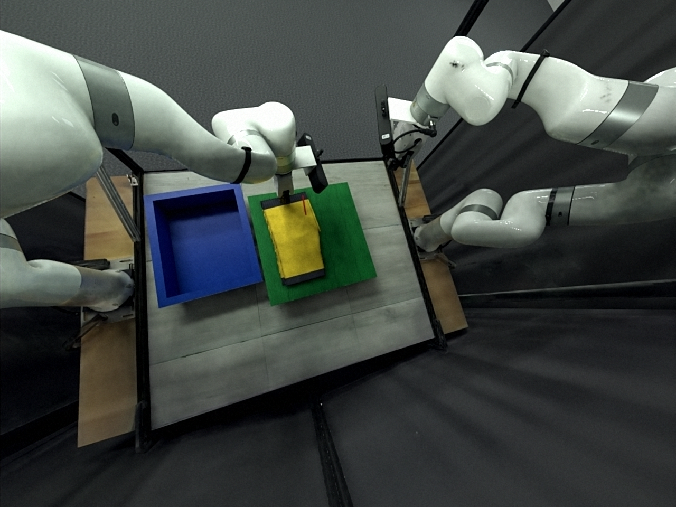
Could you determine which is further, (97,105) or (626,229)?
(626,229)

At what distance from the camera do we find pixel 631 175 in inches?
15.24

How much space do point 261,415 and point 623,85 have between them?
3.645 ft

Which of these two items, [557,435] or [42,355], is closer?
[557,435]

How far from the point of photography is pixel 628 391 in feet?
1.210

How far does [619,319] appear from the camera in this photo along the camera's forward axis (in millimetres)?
576

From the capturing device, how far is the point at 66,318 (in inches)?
34.71

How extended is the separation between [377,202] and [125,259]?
887mm

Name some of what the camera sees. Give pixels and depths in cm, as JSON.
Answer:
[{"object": "shorts", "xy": [299, 247], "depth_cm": 67.9}, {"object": "tub", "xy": [195, 247], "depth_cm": 68.8}, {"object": "board", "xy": [349, 261], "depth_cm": 71.2}]

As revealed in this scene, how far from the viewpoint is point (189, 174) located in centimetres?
74.8

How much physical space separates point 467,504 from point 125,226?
3.198ft

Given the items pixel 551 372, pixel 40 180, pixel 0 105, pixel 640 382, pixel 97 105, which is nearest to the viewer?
pixel 0 105

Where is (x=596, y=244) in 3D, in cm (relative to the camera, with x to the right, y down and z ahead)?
(82.0, -2.8, 66.0)

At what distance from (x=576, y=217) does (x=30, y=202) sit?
86.6 cm

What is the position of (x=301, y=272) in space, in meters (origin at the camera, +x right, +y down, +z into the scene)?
(-0.115, 0.060, 0.661)

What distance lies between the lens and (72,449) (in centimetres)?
60.3

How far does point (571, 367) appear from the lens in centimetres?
47.0

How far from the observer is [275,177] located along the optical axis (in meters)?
0.532
